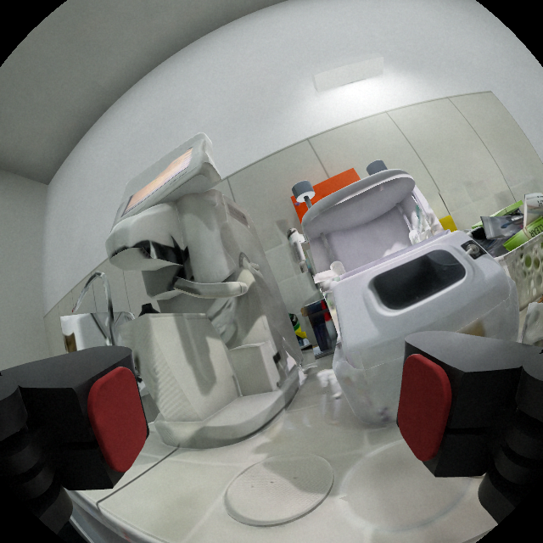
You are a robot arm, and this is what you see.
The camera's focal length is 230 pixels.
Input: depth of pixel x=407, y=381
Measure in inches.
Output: 2.6 inches
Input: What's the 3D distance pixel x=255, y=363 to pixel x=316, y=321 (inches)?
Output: 11.4 inches
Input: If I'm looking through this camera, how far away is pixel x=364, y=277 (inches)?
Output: 7.3 inches
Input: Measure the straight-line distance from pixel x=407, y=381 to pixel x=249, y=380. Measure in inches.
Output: 9.2 inches
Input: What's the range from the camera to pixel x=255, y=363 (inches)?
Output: 10.4 inches
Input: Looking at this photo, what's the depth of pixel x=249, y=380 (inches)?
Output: 10.4 inches
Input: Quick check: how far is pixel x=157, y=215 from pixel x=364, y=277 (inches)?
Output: 9.4 inches
